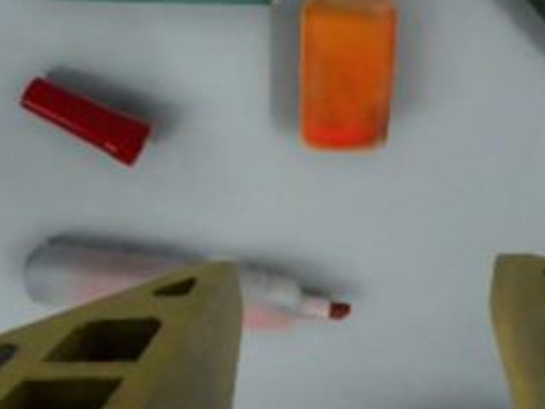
In this image, the depth of the spot at [503, 142] is roughly 159 millimetres.
The camera sees the spot at [186, 285] at a depth of 86 millimetres.
In this photo, of the spot at [501, 55] and the spot at [186, 356], the one closer to the camera is the spot at [186, 356].
The distance from the camera to the orange highlighter cap seen at [360, 22] is 123 millimetres.
Looking at the spot at [160, 128] and the spot at [529, 400], the one further back is the spot at [160, 128].
The estimated depth of the spot at [245, 24] from the camera is 141 millimetres.
